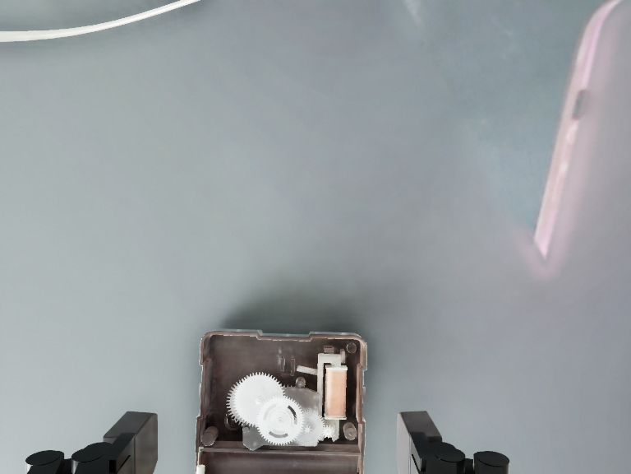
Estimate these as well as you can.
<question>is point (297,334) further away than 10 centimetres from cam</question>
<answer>Yes.</answer>
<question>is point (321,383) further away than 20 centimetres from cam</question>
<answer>No.</answer>
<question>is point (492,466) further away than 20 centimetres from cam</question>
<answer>No.</answer>
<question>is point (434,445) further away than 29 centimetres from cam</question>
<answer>No.</answer>
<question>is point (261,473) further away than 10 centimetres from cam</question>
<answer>Yes.</answer>
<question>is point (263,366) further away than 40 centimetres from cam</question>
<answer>No.</answer>
